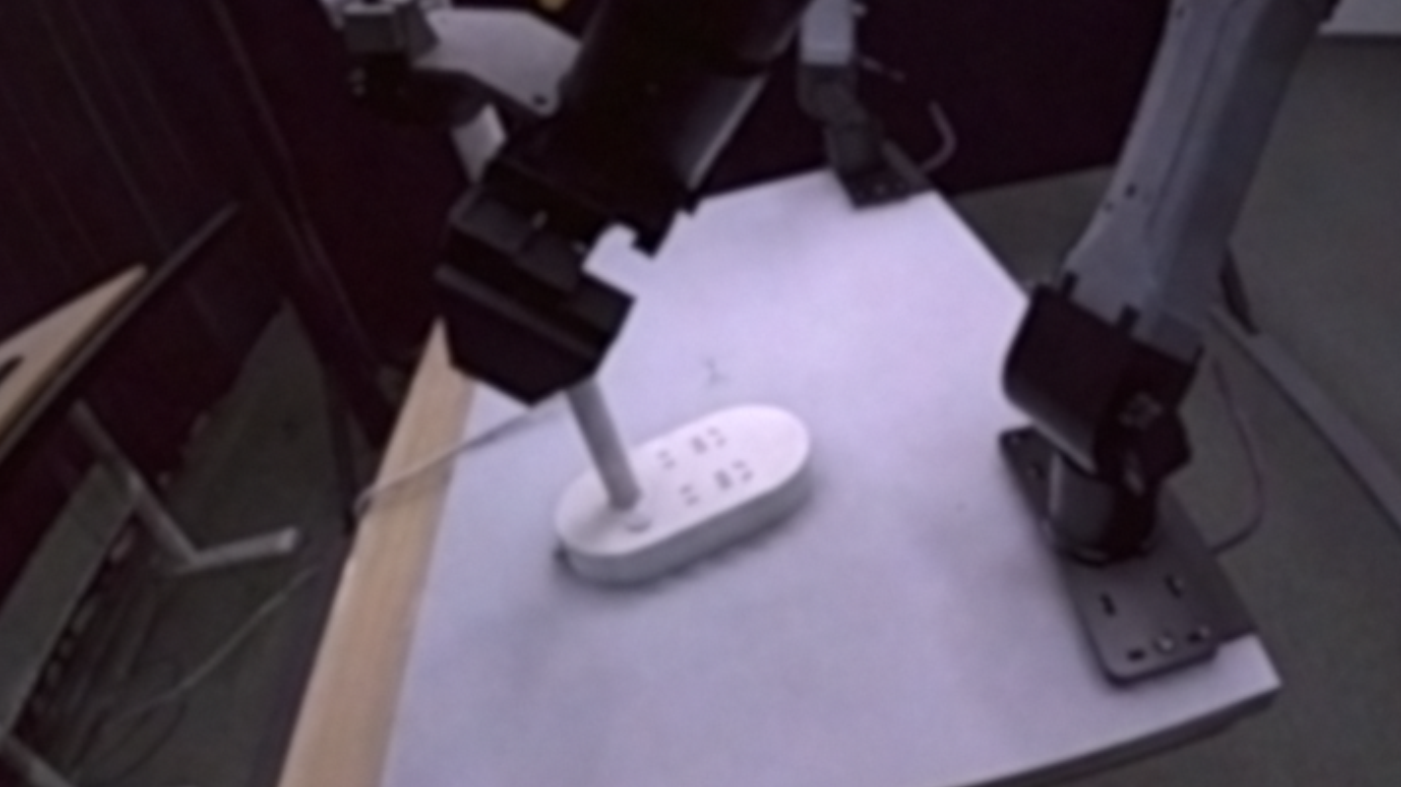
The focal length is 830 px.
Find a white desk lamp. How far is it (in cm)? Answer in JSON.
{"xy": [732, 496], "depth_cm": 50.6}
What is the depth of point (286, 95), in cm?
149.6
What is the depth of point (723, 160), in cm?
162.0
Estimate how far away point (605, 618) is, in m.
0.504
